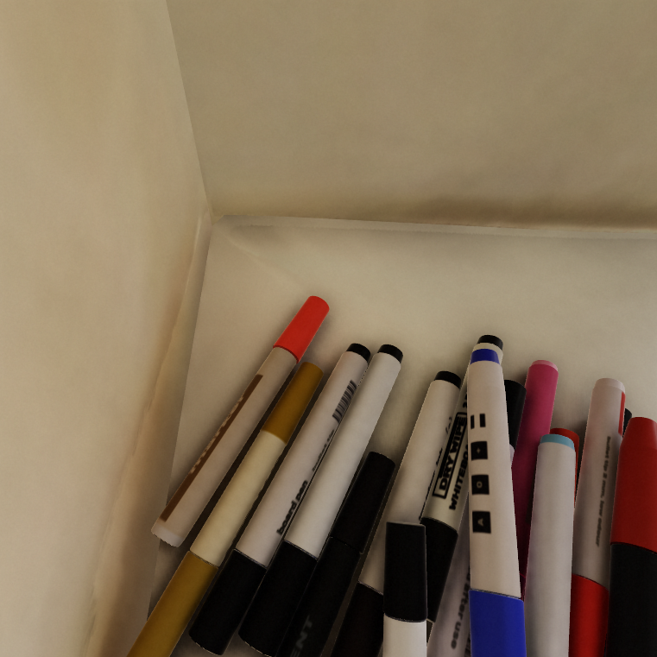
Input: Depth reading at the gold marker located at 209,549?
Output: 14.9 centimeters
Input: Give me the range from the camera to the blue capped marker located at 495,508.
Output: 15.0 centimeters
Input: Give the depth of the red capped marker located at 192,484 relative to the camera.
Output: 16.0 centimeters
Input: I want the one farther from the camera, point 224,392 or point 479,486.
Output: Point 224,392
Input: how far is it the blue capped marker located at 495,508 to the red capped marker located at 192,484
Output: 12.2 centimeters
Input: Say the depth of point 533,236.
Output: 28.1 centimeters
